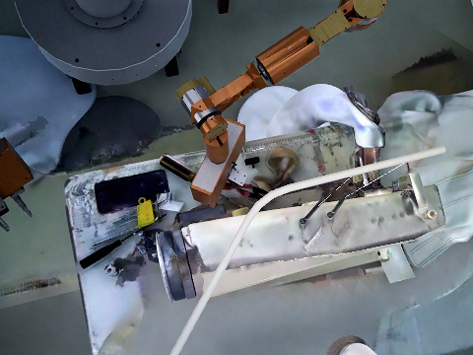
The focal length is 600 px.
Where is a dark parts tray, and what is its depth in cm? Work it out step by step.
Pixel: (134, 184)
Opposite edges: (96, 199), (167, 183)
Size in pixels = √((167 − 96)² + (199 − 183)²) = 73 px
Real size ≈ 15.7 cm
Depth = focal length × real size ÷ size in pixels = 600 × 15.7 ÷ 73 = 129.0 cm
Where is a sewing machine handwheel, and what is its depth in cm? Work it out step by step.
Pixel: (176, 285)
Opposite edges: (162, 231), (177, 300)
Size in pixels = √((177 − 162)² + (300 − 231)²) = 71 px
Real size ≈ 12.4 cm
Depth = focal length × real size ÷ size in pixels = 600 × 12.4 ÷ 71 = 104.8 cm
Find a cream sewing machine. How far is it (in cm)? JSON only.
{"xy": [363, 227], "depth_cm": 107.8}
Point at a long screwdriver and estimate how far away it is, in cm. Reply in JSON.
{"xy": [187, 177], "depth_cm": 129.8}
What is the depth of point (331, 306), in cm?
131.3
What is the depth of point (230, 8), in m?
2.238
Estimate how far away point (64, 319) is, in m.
2.008
